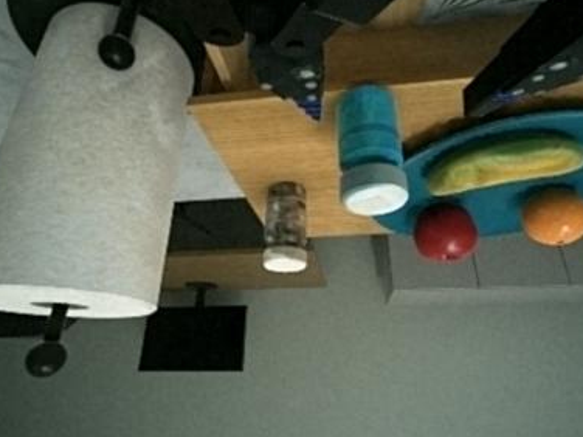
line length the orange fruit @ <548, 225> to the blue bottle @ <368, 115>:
0.250 m
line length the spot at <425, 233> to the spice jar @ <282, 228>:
0.162 m
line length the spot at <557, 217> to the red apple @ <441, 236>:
0.110 m
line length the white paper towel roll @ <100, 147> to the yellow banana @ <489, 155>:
0.306 m
